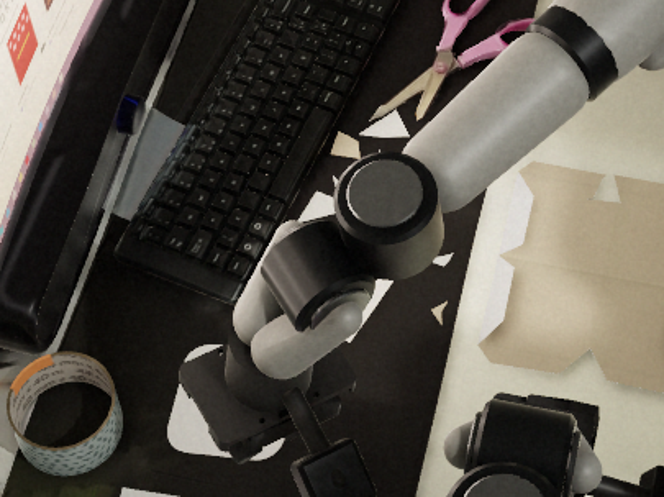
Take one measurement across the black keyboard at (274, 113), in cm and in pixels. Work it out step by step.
Physical span ≈ 10.8 cm
Edges: (213, 79), (324, 141)
Apparent span = √((324 - 213)² + (141 - 79)²) = 127 px
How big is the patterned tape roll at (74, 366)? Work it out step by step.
Physical span ≈ 8.8 cm
Edges: (43, 356), (88, 470)
Apparent span = √((88 - 43)² + (470 - 356)²) = 123 px
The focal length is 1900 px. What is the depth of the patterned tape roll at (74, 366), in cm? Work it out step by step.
Distance = focal length × physical span / apparent span = 1900 × 8.8 / 123 = 135.9 cm
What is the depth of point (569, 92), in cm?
119.0
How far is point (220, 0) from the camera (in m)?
1.603
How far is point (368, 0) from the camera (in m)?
1.583
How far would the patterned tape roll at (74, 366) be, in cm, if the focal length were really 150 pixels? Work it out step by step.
Distance = focal length × physical span / apparent span = 150 × 8.8 / 123 = 10.7 cm
